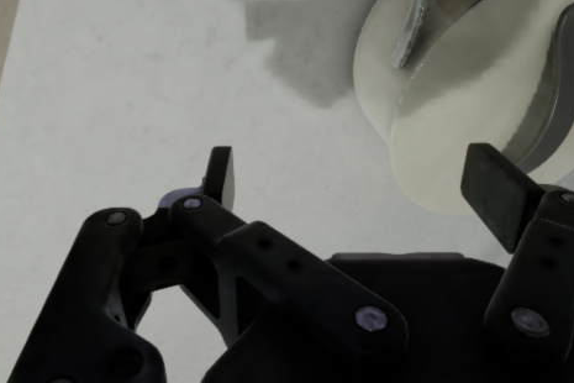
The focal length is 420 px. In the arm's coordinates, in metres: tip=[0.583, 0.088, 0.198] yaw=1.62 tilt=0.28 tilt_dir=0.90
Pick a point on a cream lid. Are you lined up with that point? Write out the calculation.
Cream lid: at (535, 51)
Spot straight below the gripper: (250, 4)
Offset right in the picture ~ 0.169 m
Offset up in the picture ~ -0.010 m
Picture right, in the arm's axes = (cos(yaw), sin(yaw)) = (cos(1.62), sin(1.62)) = (-0.049, 0.999)
Picture up, in the arm's axes = (-sin(yaw), cos(yaw)) = (-0.999, -0.049)
Move = offset right * picture right + offset up * picture up = 0.169 * (-0.049, 0.999) + (-0.010) * (-0.999, -0.049) = (0.002, 0.169) m
Target = tip + move = (0.583, 0.088) + (0.002, 0.169) = (0.585, 0.257) m
Distance to move = sqrt(0.002**2 + 0.169**2) = 0.169 m
Lined up (within 0.02 m)? 0.169 >= 0.02, so no
